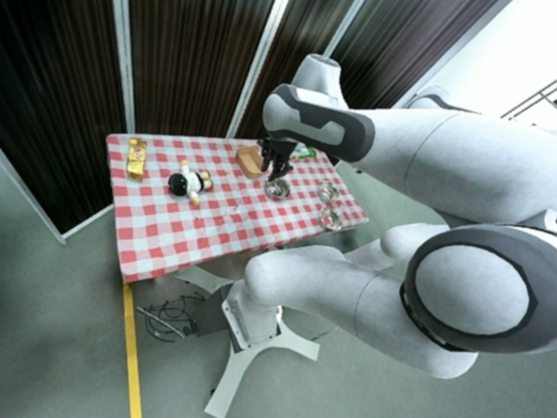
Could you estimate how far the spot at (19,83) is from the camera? 22.1 in
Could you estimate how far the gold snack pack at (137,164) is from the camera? 30.2 in
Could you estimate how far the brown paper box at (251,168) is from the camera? 43.2 in
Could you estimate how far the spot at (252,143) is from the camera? 47.7 in
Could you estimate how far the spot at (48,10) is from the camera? 21.4 in
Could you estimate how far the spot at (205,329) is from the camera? 38.1 in
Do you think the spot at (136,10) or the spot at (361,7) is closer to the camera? the spot at (136,10)
